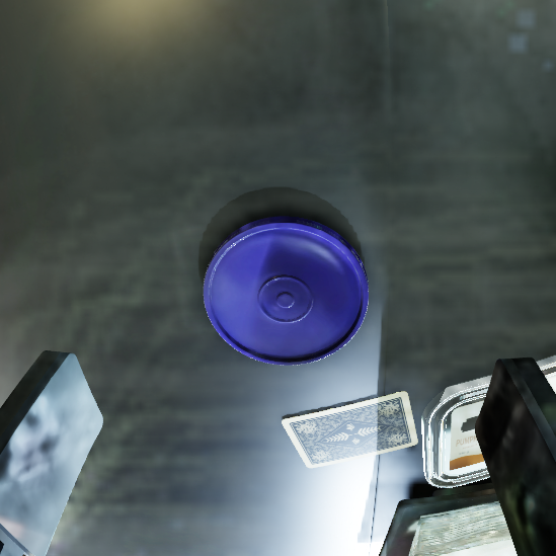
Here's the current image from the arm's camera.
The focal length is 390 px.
range the single playing card at (393, 416) to the blue round lid at (302, 267): 13.3 centimetres
grip width for the blue round lid at (302, 267): 8.7 centimetres
measured depth of the single playing card at (393, 416): 25.8 centimetres
